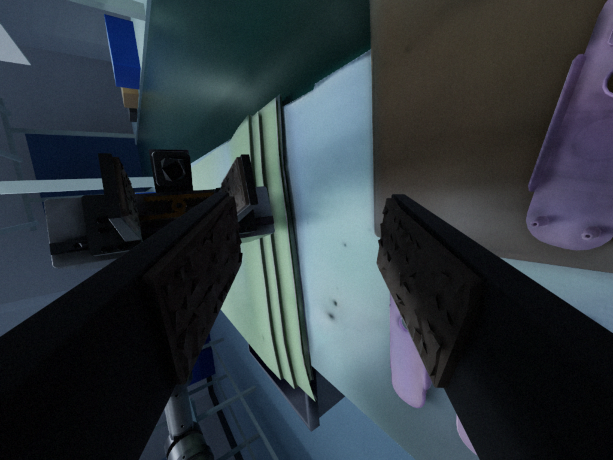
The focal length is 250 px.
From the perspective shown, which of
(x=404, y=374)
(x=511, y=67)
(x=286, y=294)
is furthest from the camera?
(x=286, y=294)

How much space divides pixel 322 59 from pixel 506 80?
17.4 cm

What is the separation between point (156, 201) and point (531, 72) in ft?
0.73

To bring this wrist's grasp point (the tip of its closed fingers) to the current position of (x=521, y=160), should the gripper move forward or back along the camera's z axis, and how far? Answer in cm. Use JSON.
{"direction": "forward", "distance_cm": 3.2}

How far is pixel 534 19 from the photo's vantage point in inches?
4.13

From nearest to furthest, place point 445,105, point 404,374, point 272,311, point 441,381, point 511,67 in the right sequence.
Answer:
point 441,381 < point 511,67 < point 445,105 < point 404,374 < point 272,311

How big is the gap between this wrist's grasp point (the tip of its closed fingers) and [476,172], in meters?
0.10

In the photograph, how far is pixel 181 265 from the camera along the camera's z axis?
0.04m

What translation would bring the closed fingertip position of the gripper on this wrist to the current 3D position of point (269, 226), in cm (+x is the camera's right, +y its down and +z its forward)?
(-3.4, -0.4, 14.0)

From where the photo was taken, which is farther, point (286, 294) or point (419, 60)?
point (286, 294)

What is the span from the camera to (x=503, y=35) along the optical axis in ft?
0.37

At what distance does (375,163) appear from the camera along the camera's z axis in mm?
183

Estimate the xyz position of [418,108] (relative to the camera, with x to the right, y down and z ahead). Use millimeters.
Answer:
(68, -74, 151)

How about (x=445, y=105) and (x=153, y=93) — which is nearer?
(x=445, y=105)

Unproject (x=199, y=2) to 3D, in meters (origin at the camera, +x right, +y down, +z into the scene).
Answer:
(-0.213, -0.453, 0.495)

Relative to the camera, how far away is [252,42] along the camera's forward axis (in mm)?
345

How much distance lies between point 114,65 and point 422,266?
191.6 cm

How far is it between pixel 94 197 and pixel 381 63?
205mm

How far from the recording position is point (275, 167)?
30.7cm

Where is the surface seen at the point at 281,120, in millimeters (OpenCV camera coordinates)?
(-29, -126, 286)

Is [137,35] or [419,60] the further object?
[137,35]

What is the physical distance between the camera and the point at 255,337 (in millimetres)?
435

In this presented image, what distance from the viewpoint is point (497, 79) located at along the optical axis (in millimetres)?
118

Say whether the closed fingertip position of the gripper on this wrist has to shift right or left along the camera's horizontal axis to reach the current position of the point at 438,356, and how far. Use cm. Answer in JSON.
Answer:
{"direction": "right", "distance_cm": 2.3}

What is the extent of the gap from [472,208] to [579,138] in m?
0.05

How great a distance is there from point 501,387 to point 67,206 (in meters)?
0.22

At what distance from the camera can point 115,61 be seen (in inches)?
52.81
